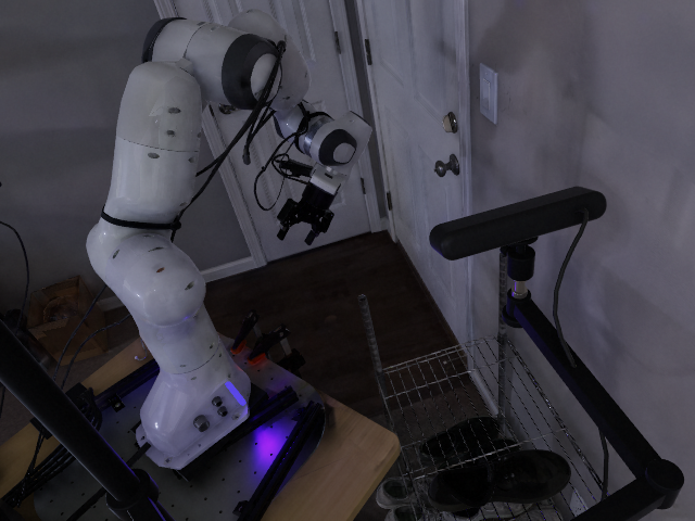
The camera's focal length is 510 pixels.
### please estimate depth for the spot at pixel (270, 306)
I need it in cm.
roughly 261 cm

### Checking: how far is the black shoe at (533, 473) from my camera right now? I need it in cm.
roughly 109 cm

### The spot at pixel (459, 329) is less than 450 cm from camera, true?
yes

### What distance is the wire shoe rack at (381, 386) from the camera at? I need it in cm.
roughly 148 cm

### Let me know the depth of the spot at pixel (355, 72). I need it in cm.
roughly 235 cm

